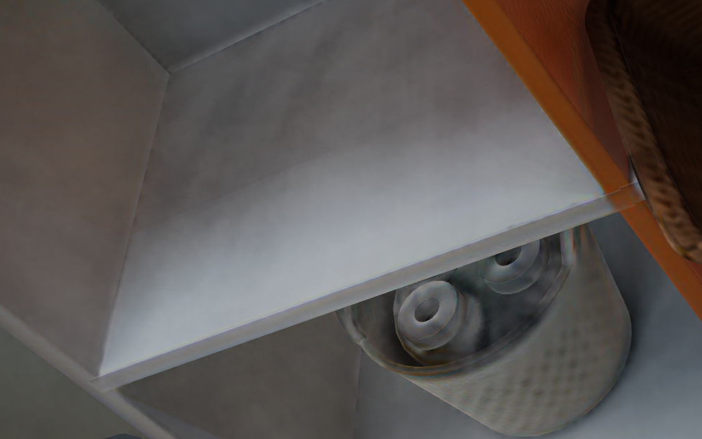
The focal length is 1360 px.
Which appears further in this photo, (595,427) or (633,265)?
(633,265)

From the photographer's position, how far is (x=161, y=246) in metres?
0.979

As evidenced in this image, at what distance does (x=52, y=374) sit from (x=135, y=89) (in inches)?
13.18

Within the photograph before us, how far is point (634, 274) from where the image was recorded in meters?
1.113

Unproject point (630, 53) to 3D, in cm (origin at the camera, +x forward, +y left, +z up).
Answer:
(74.0, -15.3, 9.1)

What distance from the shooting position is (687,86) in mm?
745

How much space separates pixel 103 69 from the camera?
1.050 meters

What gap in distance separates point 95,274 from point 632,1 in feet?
1.399

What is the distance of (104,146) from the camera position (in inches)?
40.18

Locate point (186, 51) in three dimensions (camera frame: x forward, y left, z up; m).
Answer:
(1.116, 0.136, 0.138)

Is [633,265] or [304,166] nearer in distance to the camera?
[304,166]

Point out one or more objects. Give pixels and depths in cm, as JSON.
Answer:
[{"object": "roll", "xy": [417, 312], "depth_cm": 103.8}, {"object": "off-white basket", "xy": [508, 387], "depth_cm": 99.6}]

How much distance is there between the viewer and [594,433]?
3.415ft

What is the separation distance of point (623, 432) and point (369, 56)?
343 millimetres

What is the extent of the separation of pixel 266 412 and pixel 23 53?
33.9 cm

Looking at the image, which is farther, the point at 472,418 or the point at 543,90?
the point at 472,418

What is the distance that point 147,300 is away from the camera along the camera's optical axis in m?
0.948

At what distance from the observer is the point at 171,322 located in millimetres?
916
